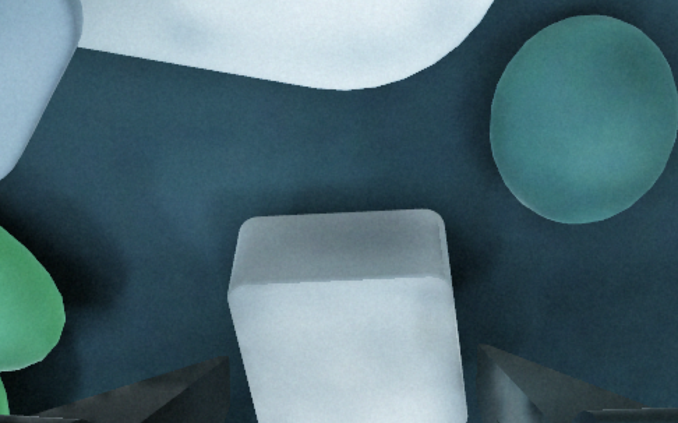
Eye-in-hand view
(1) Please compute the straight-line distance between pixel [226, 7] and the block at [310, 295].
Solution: 67 millimetres
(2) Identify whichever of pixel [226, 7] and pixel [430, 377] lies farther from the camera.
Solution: pixel [430, 377]
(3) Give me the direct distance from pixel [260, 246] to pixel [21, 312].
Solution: 43 millimetres
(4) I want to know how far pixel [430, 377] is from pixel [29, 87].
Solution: 113 millimetres
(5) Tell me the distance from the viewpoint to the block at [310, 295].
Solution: 168 millimetres
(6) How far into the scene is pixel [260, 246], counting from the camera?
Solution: 177 millimetres
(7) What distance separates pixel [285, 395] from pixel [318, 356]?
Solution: 12 millimetres
